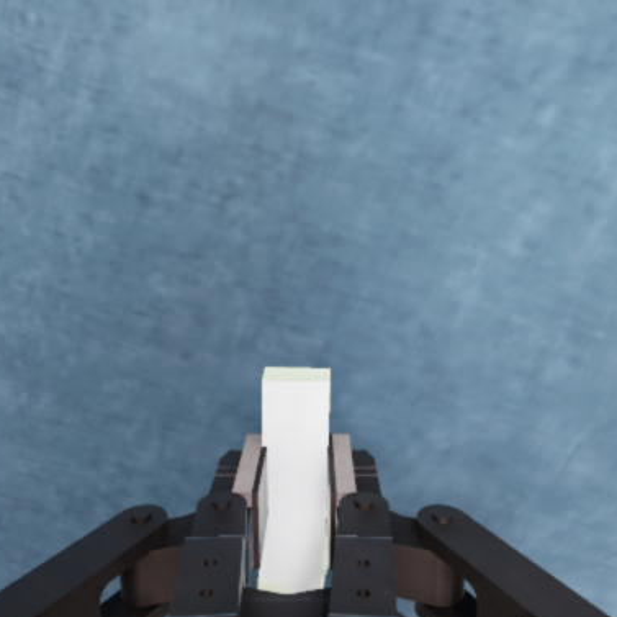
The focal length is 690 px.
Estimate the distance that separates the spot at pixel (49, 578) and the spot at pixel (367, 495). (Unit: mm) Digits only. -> 72
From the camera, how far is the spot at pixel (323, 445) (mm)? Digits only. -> 199
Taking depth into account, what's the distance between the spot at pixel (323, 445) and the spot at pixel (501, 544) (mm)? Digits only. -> 62
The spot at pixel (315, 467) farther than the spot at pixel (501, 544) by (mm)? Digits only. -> 50
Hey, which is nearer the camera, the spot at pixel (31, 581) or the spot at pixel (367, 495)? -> spot at pixel (31, 581)
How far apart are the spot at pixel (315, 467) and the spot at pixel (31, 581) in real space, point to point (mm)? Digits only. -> 84
